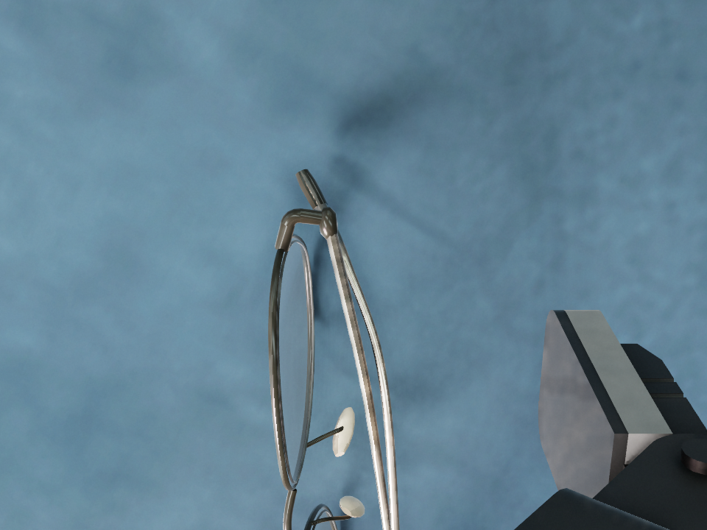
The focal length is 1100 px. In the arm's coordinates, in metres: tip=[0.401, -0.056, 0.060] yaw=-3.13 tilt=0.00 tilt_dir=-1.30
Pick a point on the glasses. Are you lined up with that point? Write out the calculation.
Glasses: at (283, 346)
Going straight down, the gripper lands at: (272, 183)
Offset right in the image ≈ 0.003 m
Offset up in the image ≈ -0.030 m
Image right, in the arm's axes = (cos(yaw), sin(yaw)) = (cos(-3.13), sin(-3.13)) = (-1.000, -0.012)
Image up, in the arm's axes = (-sin(yaw), cos(yaw)) = (0.012, -1.000)
Move = offset right × image right + offset up × image up = 0.003 × (-1.000, -0.012) + (-0.030) × (0.012, -1.000) = (-0.003, 0.030) m
New position = tip + move = (0.401, -0.056) + (-0.003, 0.030) = (0.398, -0.026) m
Distance to move = √((-0.003)² + 0.030²) = 0.030 m
Lined up (within 0.02 m)? 0.030 ≥ 0.02, so no
